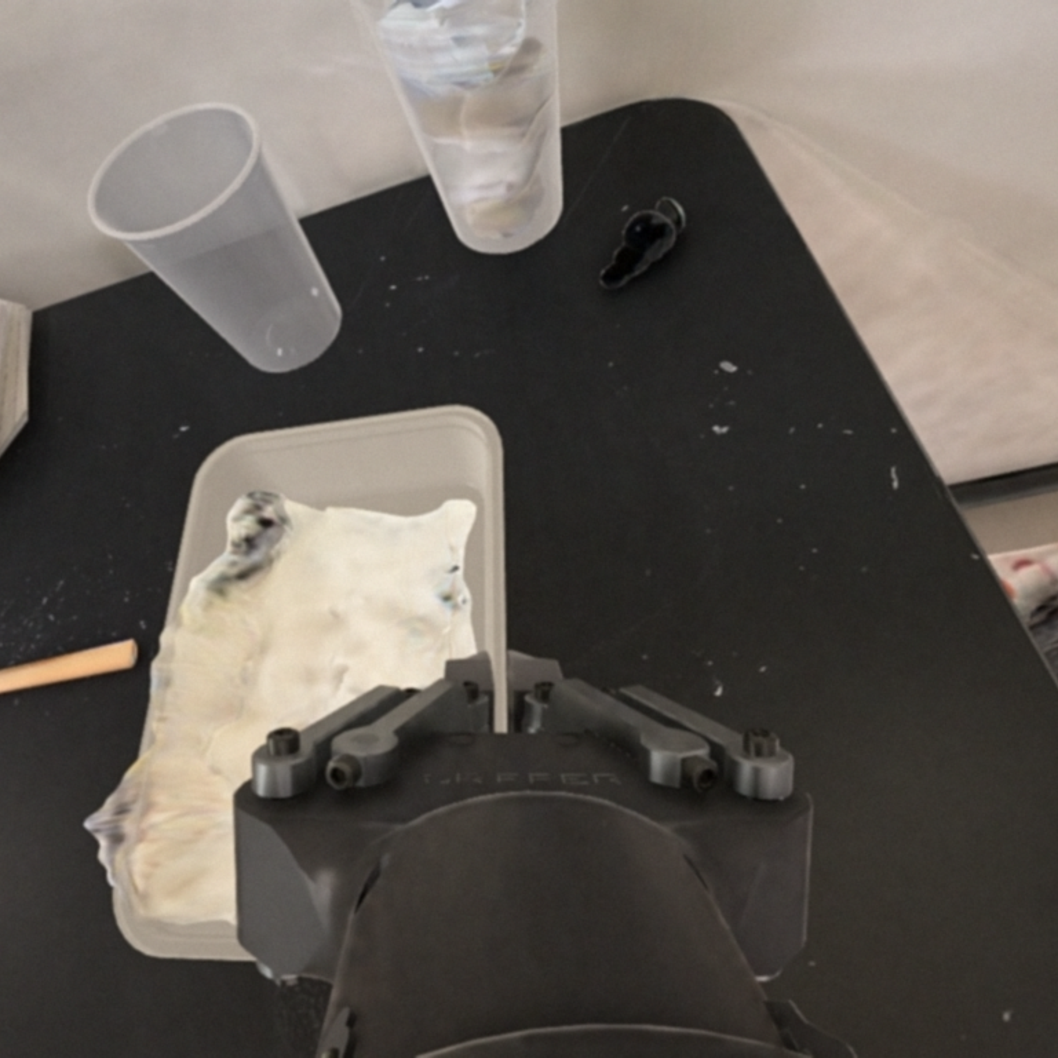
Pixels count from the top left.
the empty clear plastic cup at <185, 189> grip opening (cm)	7.0
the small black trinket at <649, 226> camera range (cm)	35.6
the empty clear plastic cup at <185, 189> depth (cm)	35.8
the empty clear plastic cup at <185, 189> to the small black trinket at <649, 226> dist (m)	0.233
